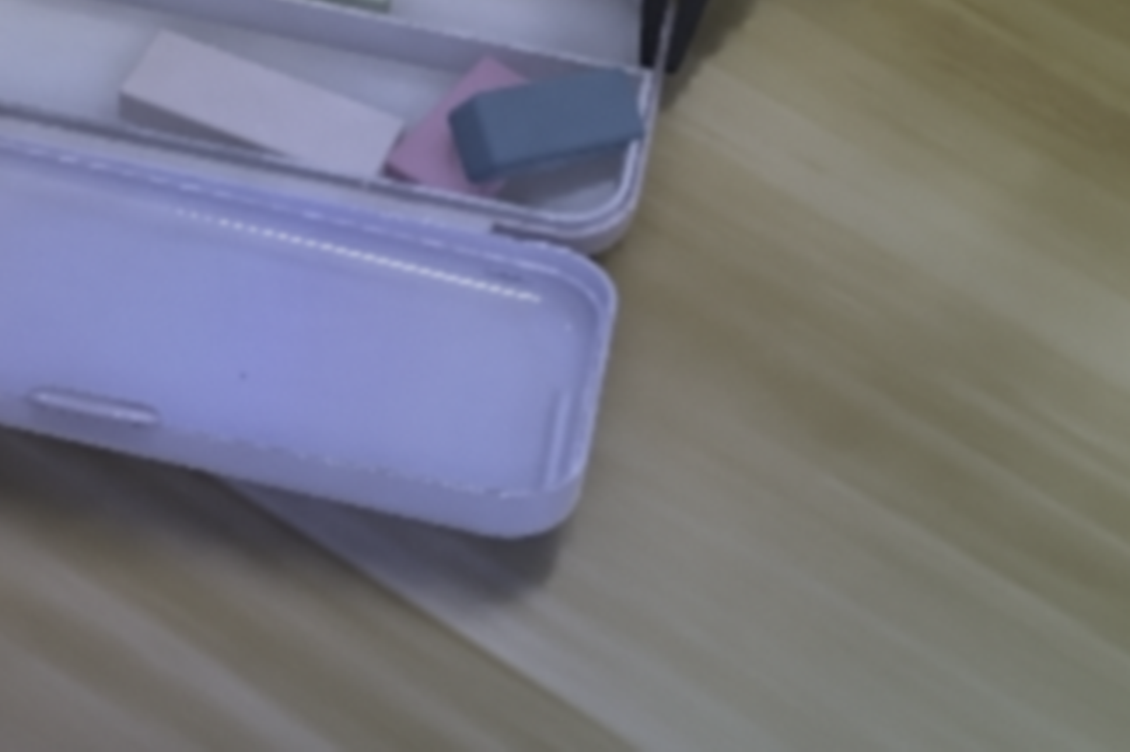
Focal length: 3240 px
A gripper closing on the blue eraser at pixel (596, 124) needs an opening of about 2.1 centimetres.
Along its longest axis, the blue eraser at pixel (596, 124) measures 4.5 centimetres.
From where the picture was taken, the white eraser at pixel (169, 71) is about 76.4 centimetres away.
